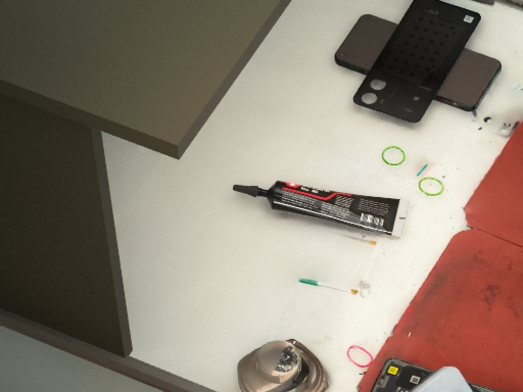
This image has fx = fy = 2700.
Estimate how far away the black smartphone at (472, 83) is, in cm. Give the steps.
Actual size ≈ 4.5 cm
Opposite edges: (450, 70), (487, 92)
Size in pixels = √((487 - 450)² + (92 - 70)²) = 43 px
Depth = focal length × actual size / size in pixels = 2700 × 4.5 / 43 = 282.6 cm
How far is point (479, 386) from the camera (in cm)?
246.4
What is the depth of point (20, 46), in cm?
221.0
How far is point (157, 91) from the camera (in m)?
2.177
